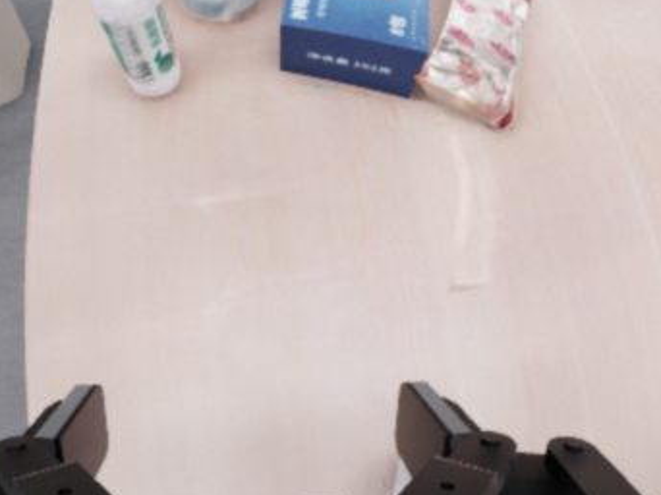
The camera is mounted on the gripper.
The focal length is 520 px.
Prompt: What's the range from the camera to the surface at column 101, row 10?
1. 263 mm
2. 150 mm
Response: 1.

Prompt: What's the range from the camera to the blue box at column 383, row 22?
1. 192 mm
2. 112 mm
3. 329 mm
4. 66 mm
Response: 3.

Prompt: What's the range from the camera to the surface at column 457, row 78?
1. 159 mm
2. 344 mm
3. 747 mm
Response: 2.

